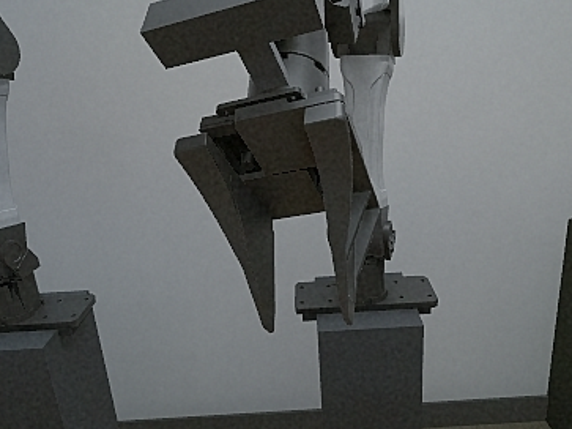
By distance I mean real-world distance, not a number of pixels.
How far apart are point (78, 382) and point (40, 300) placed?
135 mm

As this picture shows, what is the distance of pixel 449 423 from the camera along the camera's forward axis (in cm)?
153.7

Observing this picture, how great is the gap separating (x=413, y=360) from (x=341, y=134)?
495mm

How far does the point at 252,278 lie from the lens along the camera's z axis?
275mm

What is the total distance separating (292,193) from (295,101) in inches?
3.07

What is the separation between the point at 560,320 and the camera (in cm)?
136.8

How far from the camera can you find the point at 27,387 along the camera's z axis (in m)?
0.671

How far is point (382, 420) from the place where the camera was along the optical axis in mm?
681

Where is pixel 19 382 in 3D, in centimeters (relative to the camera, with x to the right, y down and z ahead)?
(-35.3, 21.9, 66.8)

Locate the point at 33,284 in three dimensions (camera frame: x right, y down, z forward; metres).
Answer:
(-0.357, 0.095, 0.697)

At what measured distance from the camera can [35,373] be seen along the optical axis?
0.662 metres

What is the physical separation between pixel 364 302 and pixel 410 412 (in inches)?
6.73

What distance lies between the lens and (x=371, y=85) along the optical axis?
573 millimetres

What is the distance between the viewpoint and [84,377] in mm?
757

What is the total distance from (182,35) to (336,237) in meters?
0.133

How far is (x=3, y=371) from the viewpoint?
2.172 ft

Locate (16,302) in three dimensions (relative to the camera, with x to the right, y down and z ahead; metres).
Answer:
(-0.369, 0.115, 0.678)
